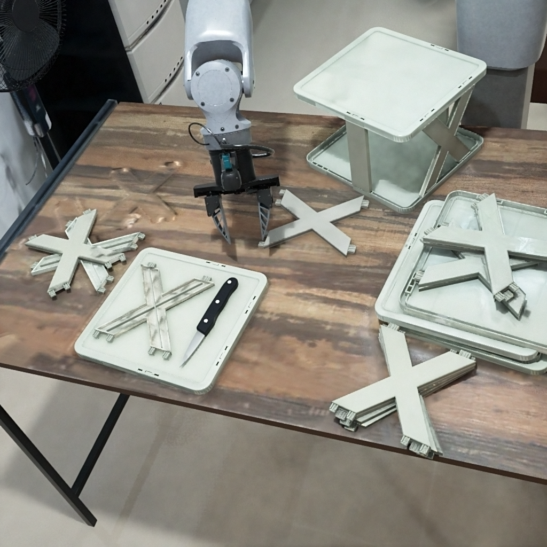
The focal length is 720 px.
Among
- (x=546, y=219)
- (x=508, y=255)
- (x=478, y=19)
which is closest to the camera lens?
(x=508, y=255)

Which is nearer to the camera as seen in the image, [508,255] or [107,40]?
[508,255]

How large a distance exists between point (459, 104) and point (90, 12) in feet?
3.999

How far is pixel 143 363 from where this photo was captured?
1134mm

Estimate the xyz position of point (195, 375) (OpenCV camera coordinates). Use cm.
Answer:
(-12.0, 15.6, 110.3)

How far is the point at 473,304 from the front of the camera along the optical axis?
106.9 centimetres

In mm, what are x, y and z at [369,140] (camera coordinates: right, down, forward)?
(189, -262, 1419)

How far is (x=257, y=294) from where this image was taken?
1188 mm

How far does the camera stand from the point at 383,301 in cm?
110.5

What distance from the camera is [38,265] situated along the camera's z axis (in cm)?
132.7

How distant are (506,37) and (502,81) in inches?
4.08

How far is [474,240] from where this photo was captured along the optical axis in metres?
1.093

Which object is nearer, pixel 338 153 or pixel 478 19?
pixel 478 19

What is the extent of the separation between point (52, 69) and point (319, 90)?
1.260 m

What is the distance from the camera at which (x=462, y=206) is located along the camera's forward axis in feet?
3.936

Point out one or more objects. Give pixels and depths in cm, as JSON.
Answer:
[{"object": "pale stool", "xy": [384, 86], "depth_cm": 124.6}]

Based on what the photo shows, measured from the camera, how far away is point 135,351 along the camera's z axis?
115.2 centimetres

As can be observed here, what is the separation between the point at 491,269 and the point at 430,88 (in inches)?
14.00
